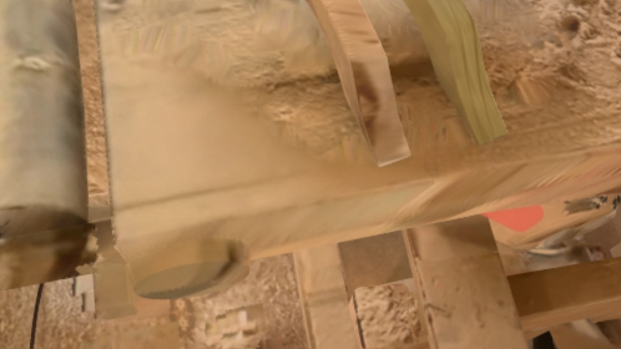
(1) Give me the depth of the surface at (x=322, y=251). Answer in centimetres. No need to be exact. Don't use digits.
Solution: fifty-six centimetres
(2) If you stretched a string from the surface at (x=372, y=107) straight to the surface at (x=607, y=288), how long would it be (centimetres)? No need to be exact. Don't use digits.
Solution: thirty-four centimetres
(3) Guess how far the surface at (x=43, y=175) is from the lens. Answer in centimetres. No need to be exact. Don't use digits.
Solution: thirty-four centimetres
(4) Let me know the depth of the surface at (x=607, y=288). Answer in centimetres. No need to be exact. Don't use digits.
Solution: fifty-five centimetres
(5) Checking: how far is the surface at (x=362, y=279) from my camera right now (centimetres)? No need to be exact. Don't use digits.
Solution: ninety centimetres
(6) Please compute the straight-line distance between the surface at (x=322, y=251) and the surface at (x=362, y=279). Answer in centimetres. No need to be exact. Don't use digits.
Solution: thirty-five centimetres
